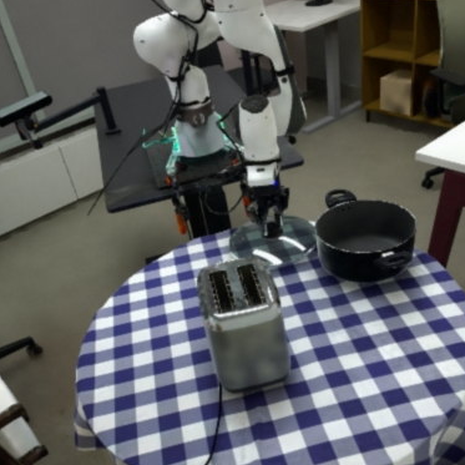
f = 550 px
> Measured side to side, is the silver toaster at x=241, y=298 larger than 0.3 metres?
no
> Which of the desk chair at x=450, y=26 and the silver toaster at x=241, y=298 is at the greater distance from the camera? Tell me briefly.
Farther: the desk chair
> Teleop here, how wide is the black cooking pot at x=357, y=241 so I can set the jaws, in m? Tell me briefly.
0.25 metres or so.
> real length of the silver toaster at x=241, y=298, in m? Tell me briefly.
I'd put the silver toaster at x=241, y=298 at 0.27 metres.
